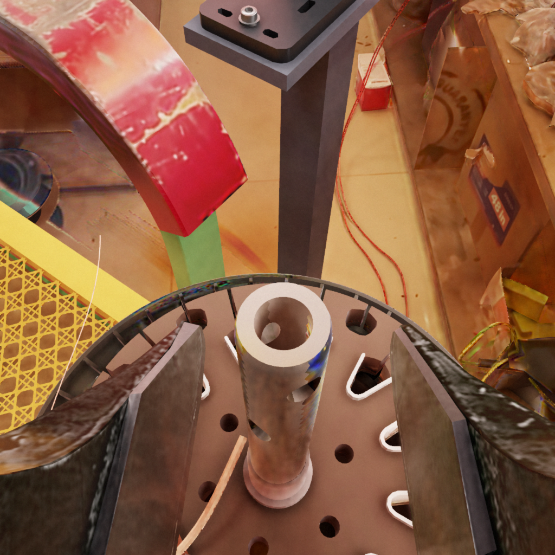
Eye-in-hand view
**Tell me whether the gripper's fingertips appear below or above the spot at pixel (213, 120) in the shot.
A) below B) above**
A) below

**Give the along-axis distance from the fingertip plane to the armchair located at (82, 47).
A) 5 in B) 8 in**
A) 5 in

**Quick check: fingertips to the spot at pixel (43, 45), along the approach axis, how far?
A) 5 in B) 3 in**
A) 5 in

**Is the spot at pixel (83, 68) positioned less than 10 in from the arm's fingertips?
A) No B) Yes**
B) Yes

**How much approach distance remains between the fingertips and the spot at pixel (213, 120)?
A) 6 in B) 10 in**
A) 6 in

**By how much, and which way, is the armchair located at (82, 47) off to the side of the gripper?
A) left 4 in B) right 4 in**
A) left 4 in

